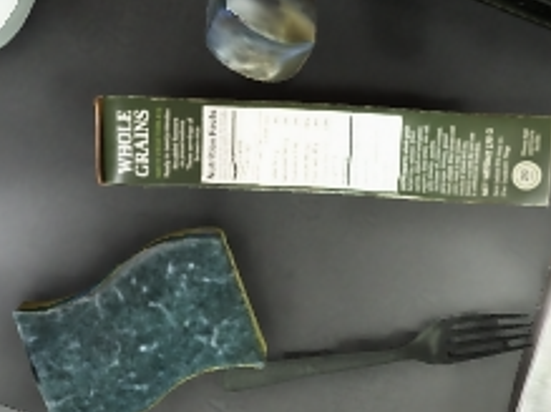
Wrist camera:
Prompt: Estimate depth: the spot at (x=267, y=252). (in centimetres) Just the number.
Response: 40.2

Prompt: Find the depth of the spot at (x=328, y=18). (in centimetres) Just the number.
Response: 39.6

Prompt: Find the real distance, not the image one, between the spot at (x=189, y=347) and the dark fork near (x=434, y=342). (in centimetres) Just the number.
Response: 12.5

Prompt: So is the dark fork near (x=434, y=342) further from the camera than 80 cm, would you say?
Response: nope

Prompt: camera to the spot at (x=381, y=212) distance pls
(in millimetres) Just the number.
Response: 404

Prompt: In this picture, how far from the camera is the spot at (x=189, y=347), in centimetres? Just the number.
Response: 37.6

